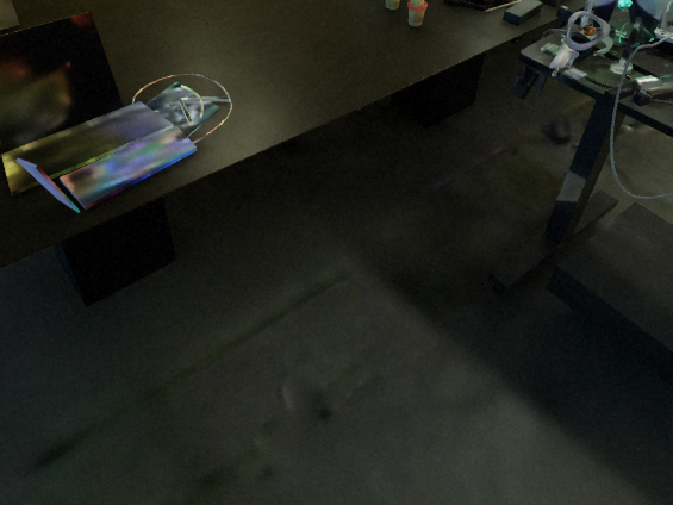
How far is the spot at (94, 336) from where the picture was taken?
a: 7.48 m
b: 3.68 m
c: 0.89 m
d: 1.81 m
-> d
ok so the spot at (17, 22) and the spot at (94, 290), which one is further away from the camera in this shot
a: the spot at (17, 22)
b: the spot at (94, 290)
-> b
The spot at (244, 265): less than 1 m from camera?
a: Yes
b: No
-> b
Need to know the nearer one: the spot at (483, 103) or the spot at (22, 485).
a: the spot at (22, 485)
b: the spot at (483, 103)
-> a
Tell me how far it is between the spot at (94, 336) and the spot at (17, 22).
a: 0.89 m
b: 1.76 m
-> a
Distance between the spot at (244, 265) and the spot at (94, 290) please
a: 0.21 m
b: 0.97 m
c: 0.45 m
d: 0.10 m
-> c
Judging from the image, how far is the spot at (22, 485) from the spot at (483, 103)?
a: 2.14 m
b: 1.11 m
c: 0.58 m
-> a
